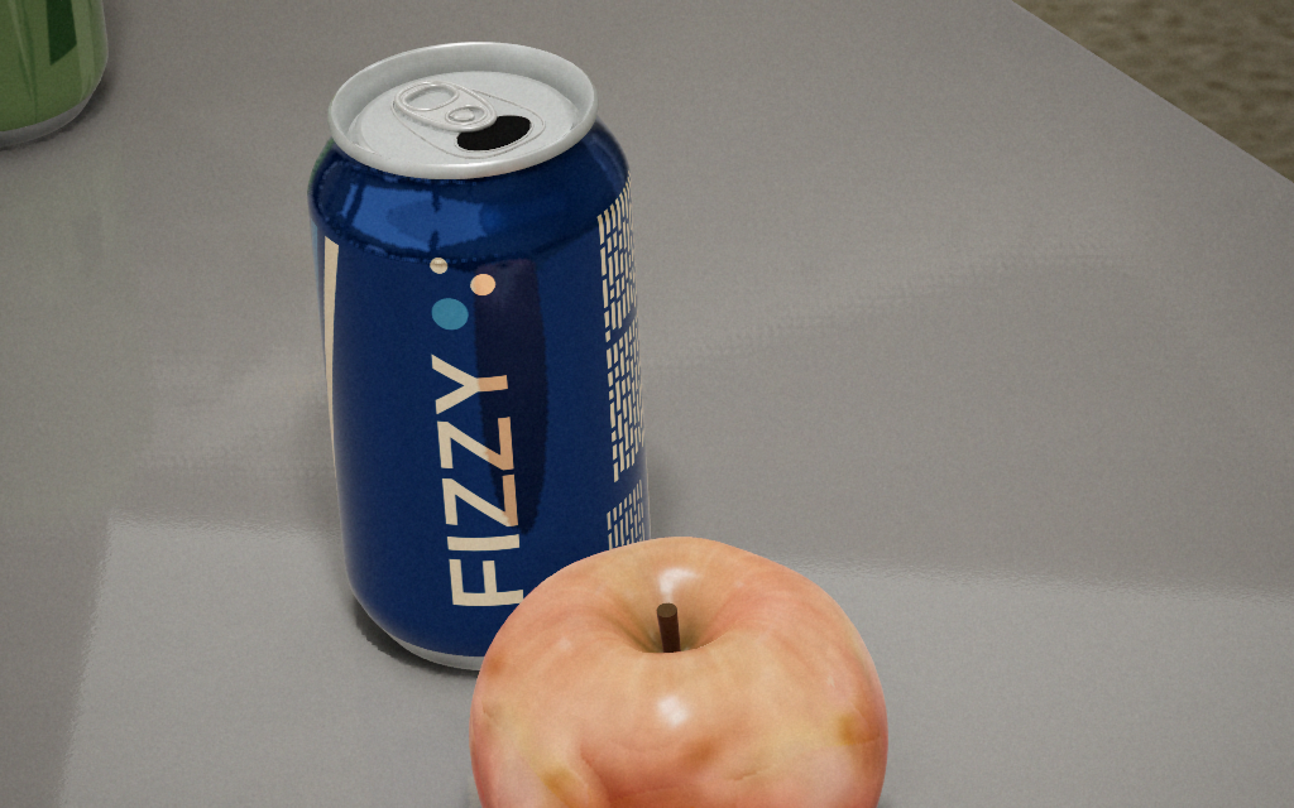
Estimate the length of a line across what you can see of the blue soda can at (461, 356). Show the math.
True span ≈ 6.5 cm
Edge pixels: (324, 370), (640, 338)
Span in pixels = √((640 − 324)² + (370 − 338)²) = 318 px
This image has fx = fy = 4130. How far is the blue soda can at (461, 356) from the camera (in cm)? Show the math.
Depth = focal length × true span / span in pixels = 4130 × 6.5 / 318 = 84.4 cm
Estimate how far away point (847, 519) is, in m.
0.92
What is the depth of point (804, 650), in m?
0.76
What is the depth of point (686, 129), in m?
1.07
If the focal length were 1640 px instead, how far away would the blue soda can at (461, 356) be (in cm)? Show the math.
Depth = focal length × true span / span in pixels = 1640 × 6.5 / 318 = 33.5 cm
